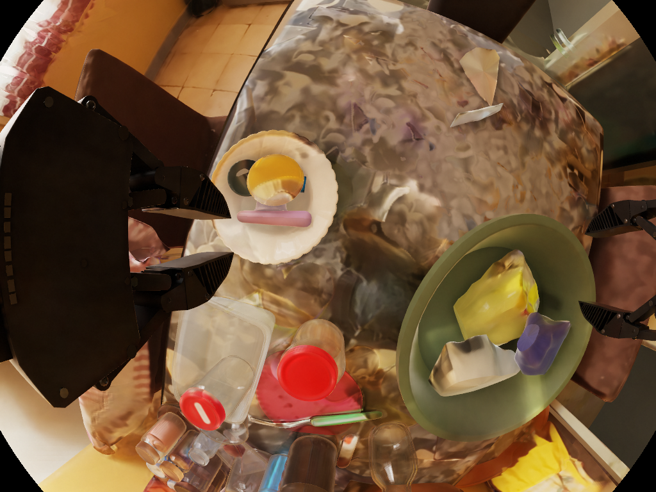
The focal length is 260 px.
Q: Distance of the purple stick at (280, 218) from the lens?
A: 28.6 cm.
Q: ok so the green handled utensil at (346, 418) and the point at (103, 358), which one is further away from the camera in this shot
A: The green handled utensil at (346, 418).
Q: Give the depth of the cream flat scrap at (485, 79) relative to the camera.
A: 28.2 cm.
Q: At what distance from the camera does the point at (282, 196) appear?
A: 27.7 cm.
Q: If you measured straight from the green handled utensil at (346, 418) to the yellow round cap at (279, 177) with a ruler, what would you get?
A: 34.5 cm.
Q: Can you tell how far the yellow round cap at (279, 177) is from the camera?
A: 27.9 cm.
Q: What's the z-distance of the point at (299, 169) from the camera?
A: 28.4 cm.
